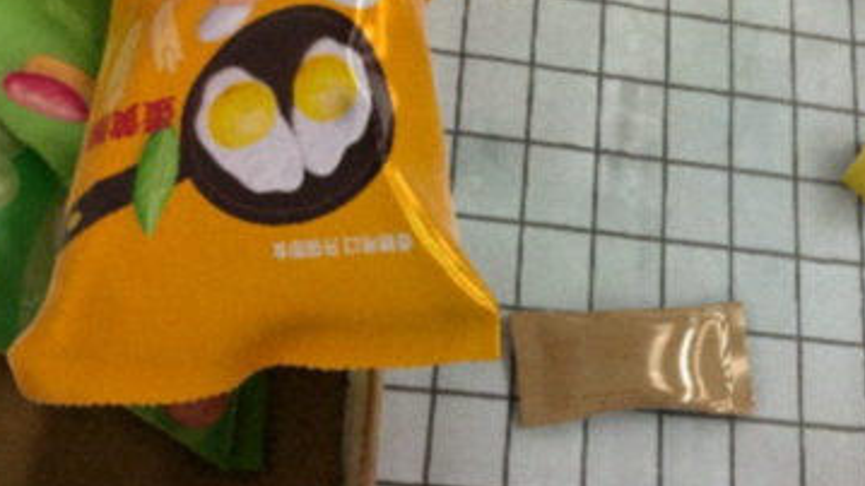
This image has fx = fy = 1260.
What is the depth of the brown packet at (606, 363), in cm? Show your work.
True span ≈ 12.4 cm
Edge pixels: (516, 369), (746, 354)
Span in pixels = √((746 − 516)² + (369 − 354)²) = 230 px
Depth = focal length × true span ÷ span in pixels = 1260 × 12.4 ÷ 230 = 67.9 cm
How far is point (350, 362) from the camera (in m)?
0.412
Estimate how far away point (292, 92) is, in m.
0.426
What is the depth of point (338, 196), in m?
0.414
